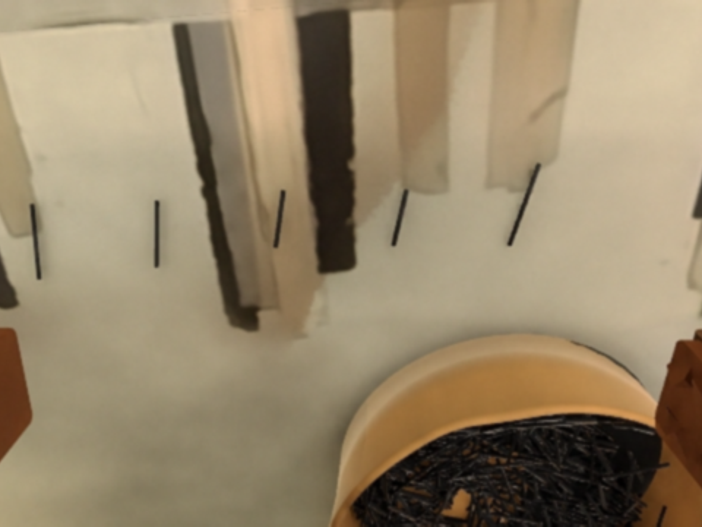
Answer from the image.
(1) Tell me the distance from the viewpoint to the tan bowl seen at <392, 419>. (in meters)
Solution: roughly 0.201 m
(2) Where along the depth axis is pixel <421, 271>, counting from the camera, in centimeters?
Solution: roughly 20.2 cm
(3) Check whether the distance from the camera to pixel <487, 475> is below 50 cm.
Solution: yes
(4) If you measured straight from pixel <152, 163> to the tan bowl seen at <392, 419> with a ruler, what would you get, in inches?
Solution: roughly 4.5 in
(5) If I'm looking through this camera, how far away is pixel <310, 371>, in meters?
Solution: roughly 0.223 m
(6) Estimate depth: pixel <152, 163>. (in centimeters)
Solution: roughly 18.1 cm
